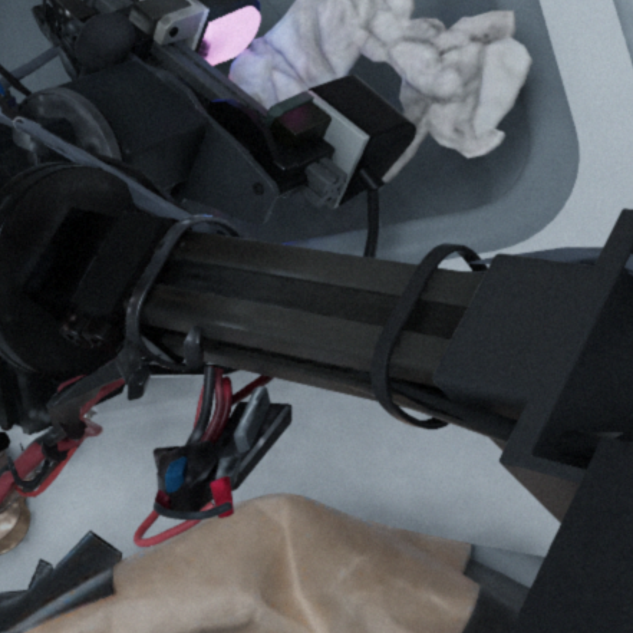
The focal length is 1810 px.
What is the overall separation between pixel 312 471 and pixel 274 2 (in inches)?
7.92

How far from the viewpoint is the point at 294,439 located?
1.804ft

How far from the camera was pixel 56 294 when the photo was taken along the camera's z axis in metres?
0.379

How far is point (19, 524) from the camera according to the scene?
534 millimetres

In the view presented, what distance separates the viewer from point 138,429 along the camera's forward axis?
54.9 centimetres

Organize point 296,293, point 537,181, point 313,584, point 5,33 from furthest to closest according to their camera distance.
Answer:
point 5,33 → point 537,181 → point 313,584 → point 296,293

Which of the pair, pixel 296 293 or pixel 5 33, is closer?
pixel 296 293

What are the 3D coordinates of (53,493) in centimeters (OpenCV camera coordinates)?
(-7.8, 5.3, 54.2)

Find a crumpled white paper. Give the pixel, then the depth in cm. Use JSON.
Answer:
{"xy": [336, 9], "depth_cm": 57.4}

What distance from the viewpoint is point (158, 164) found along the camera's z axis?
512 millimetres

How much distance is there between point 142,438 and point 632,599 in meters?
0.312

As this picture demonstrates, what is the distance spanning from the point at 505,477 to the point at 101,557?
0.135 meters

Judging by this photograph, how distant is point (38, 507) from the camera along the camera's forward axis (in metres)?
0.541

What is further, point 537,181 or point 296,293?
point 537,181

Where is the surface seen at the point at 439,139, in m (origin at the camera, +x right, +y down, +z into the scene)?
(0.039, -0.055, 0.564)

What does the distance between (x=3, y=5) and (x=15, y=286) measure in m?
0.301

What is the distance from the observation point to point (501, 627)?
18.00 inches

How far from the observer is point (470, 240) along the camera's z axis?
22.36 inches
